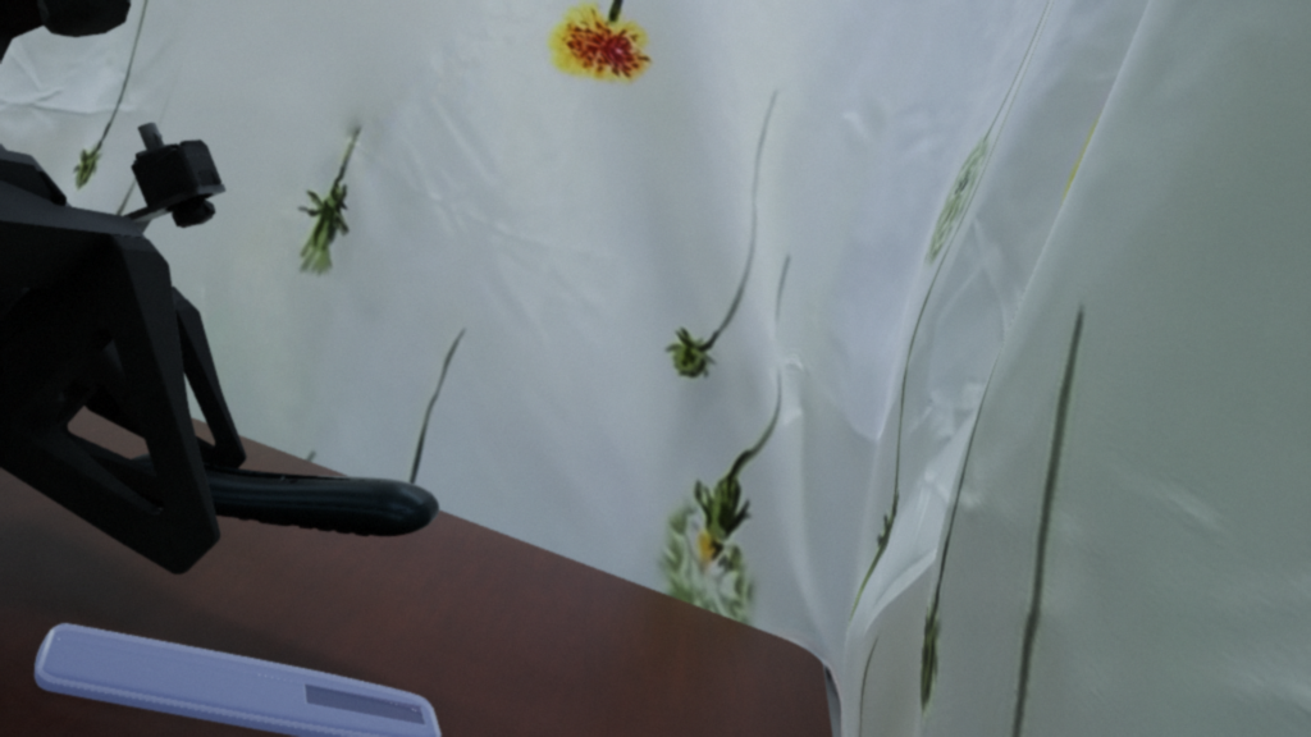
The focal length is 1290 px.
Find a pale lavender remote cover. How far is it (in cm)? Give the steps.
Location: (150, 678)
Edge pixels: (37, 653), (438, 727)
Size in pixels = sqrt((438 - 37)^2 + (727 - 653)^2) = 408 px
Actual size ≈ 16.2 cm
Depth = focal length * actual size / size in pixels = 1290 * 16.2 / 408 = 51.2 cm
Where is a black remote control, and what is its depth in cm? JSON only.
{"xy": [401, 504], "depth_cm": 55.6}
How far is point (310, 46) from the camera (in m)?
0.96
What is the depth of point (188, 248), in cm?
99.2
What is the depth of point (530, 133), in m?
0.94
